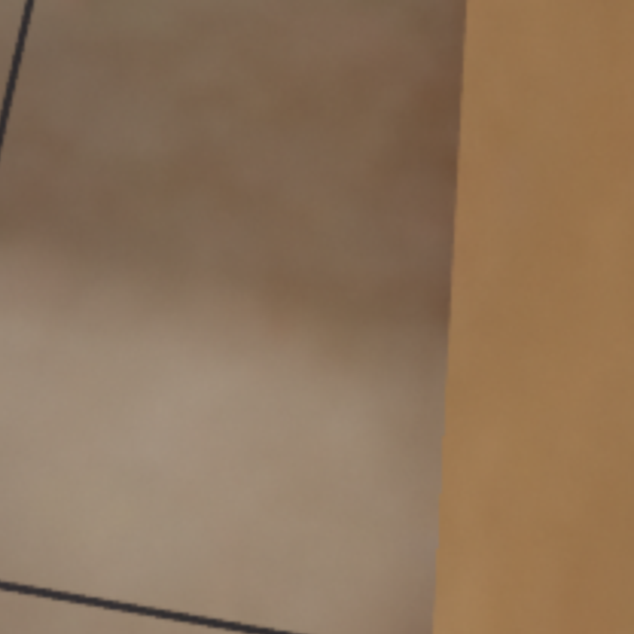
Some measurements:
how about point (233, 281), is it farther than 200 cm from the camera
no

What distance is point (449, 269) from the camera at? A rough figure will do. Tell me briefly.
From the viewpoint of this photo, point (449, 269) is 98 cm away.

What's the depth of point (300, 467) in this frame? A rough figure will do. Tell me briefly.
Point (300, 467) sits 89 cm from the camera.

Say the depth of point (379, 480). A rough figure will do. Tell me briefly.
Relative to the camera, point (379, 480) sits at a depth of 89 cm.

